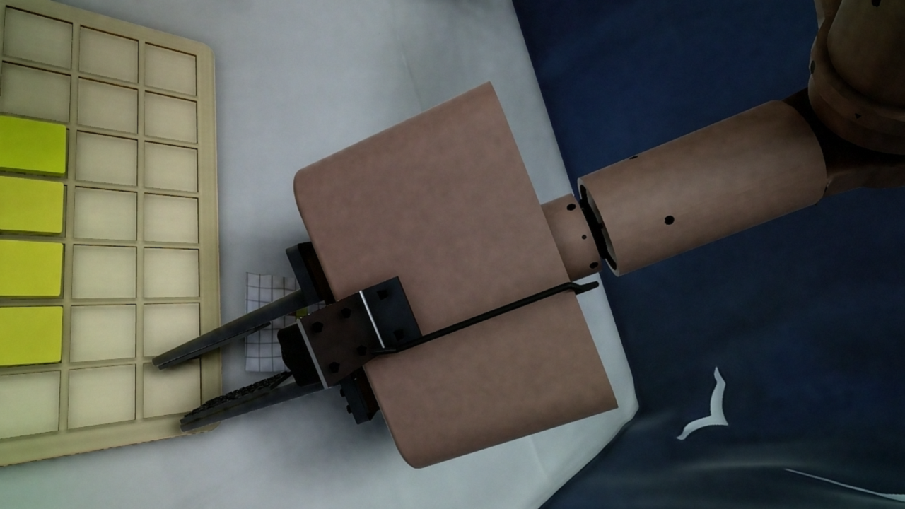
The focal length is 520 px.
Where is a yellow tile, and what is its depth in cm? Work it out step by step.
Pixel: (45, 142)
Edges: (29, 173), (34, 120)
Span in the image = √((34 - 29)² + (173 - 120)²) = 53 px
True span ≈ 2.6 cm
Depth = focal length · true span / span in the image = 520 · 2.6 / 53 = 25.5 cm
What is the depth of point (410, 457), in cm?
22.6
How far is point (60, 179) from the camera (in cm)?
25.3
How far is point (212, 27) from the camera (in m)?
0.329
